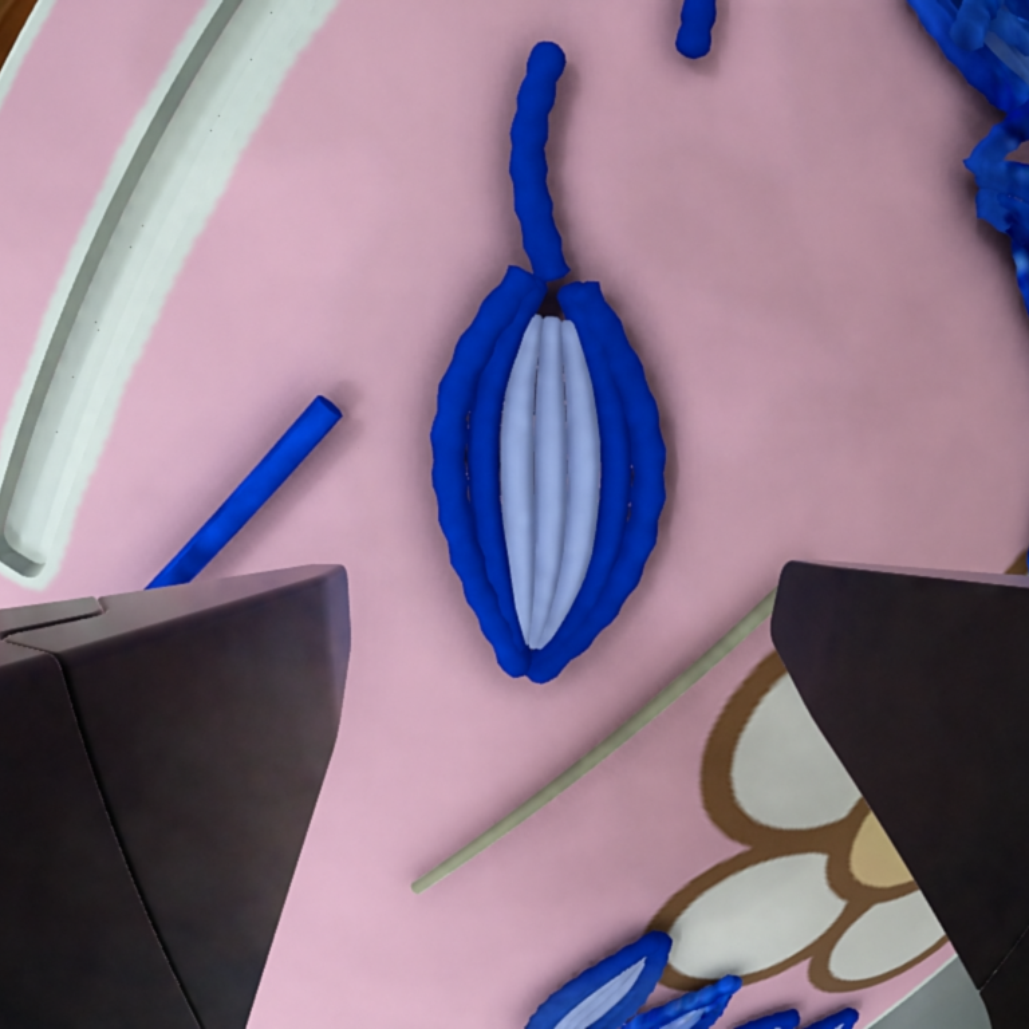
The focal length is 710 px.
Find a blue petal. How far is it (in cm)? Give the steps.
Position in the image: (541, 603)
Edges: (439, 382), (630, 345)
Size in the image = sqrt((630 - 439)^2 + (382 - 345)^2) = 195 px
Real size: about 3.1 cm
Distance from the camera = focal length * real size / size in the image = 710 * 3.1 / 195 = 11.3 cm
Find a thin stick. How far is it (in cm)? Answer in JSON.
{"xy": [761, 607], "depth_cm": 12.6}
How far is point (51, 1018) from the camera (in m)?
0.021
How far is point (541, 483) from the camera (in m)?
0.115
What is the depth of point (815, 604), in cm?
7.0
